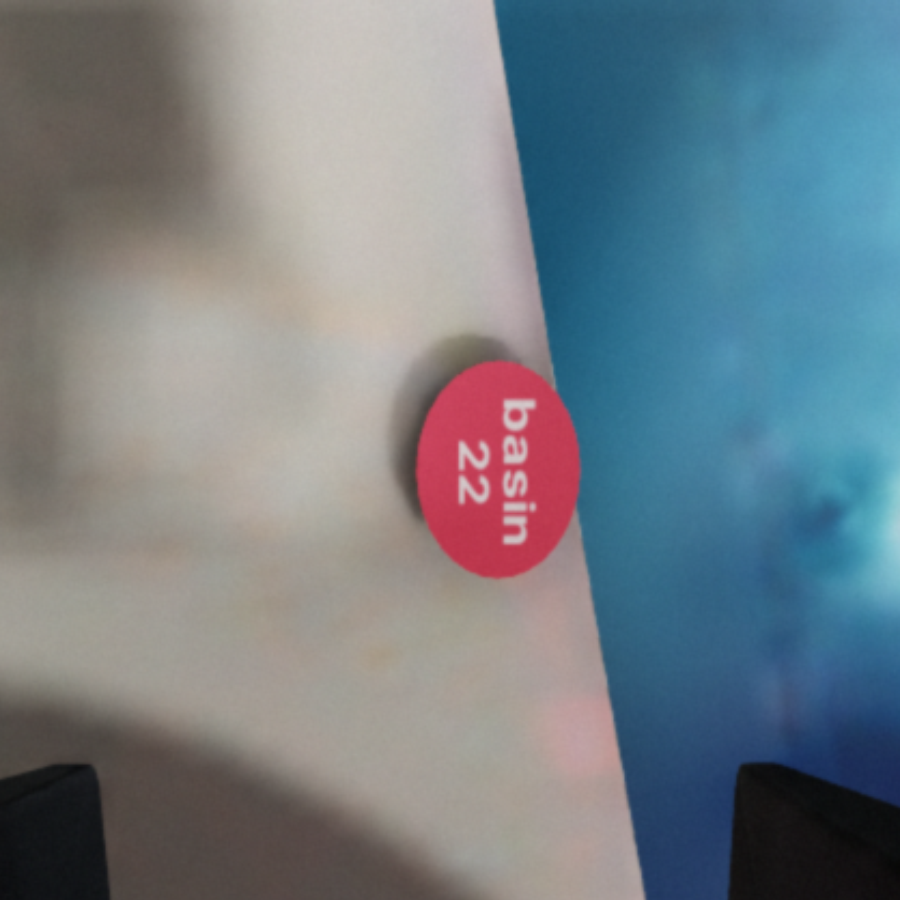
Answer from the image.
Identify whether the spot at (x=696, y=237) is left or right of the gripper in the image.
right
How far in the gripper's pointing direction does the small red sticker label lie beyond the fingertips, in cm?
7.0
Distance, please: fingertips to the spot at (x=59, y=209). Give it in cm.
9.2
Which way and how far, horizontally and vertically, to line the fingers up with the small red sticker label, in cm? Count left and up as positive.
-0.3, +0.8
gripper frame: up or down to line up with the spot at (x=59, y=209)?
up
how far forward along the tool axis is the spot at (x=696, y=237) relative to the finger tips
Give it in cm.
29.9
